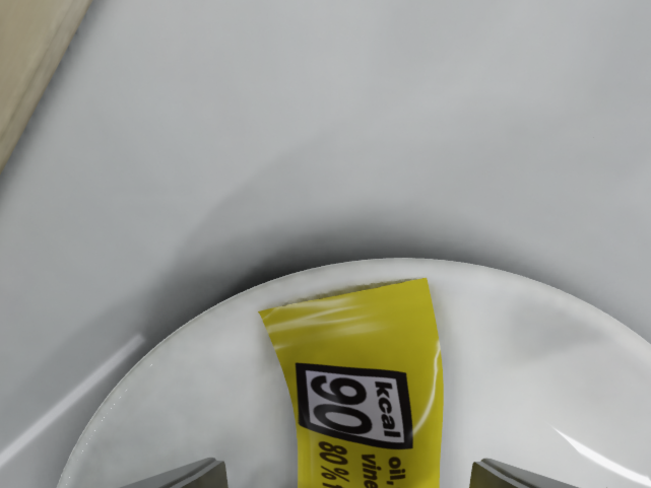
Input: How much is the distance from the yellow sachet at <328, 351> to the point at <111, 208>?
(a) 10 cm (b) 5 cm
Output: b
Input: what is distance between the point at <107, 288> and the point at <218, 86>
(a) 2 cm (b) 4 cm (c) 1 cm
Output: b
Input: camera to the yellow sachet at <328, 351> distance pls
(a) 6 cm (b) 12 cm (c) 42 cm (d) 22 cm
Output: b
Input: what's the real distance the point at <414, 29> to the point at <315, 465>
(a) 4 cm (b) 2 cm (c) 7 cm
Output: c
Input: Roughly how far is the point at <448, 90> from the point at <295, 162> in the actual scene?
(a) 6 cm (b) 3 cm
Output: b
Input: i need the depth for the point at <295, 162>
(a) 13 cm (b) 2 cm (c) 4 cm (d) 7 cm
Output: a
